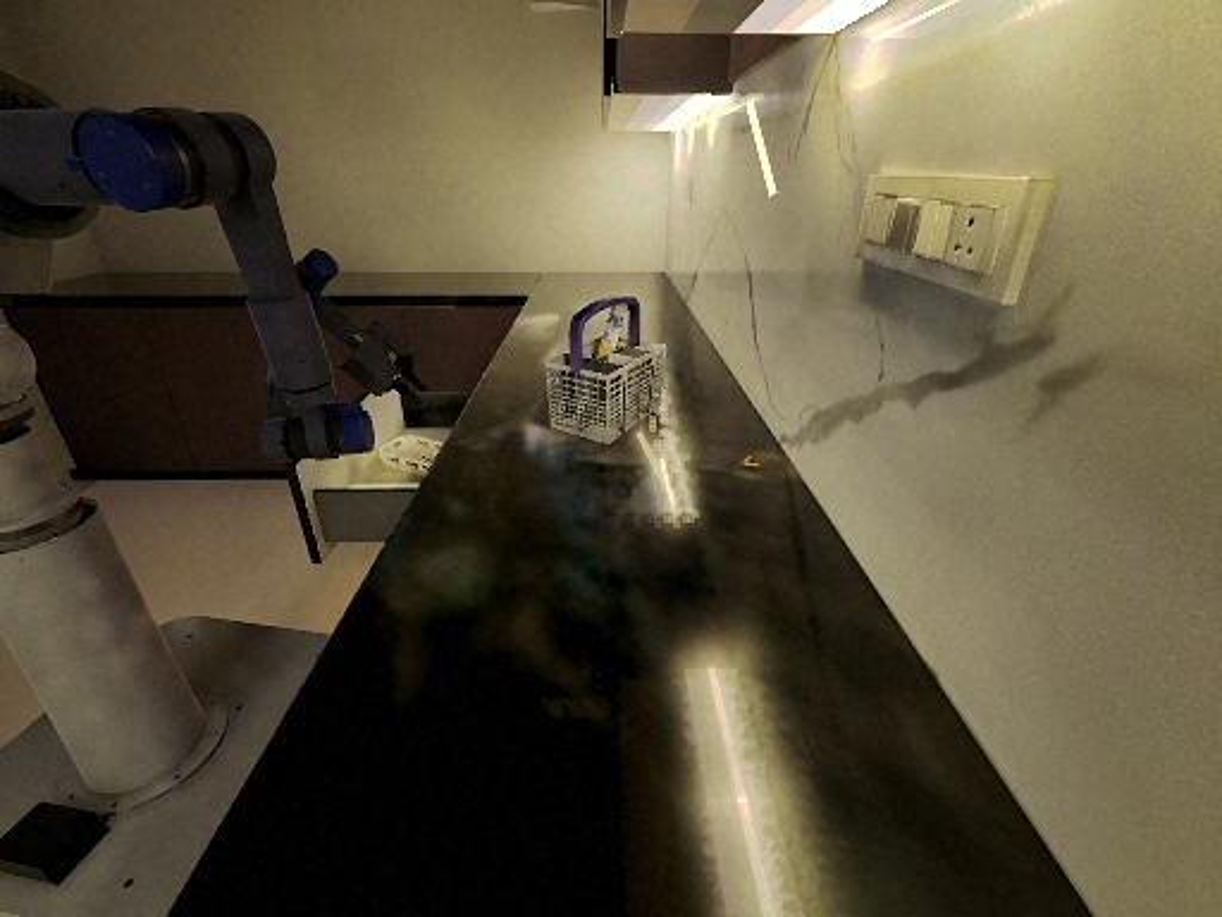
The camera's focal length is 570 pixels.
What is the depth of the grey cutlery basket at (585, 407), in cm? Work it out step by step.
Real size: about 24.8 cm
Edges: (605, 299), (605, 443)
Apparent size = 443 - 299 = 144 px
Distance from the camera = focal length * real size / apparent size = 570 * 24.8 / 144 = 98.2 cm
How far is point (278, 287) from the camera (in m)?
0.712
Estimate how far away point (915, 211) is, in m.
0.530
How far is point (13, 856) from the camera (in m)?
0.852
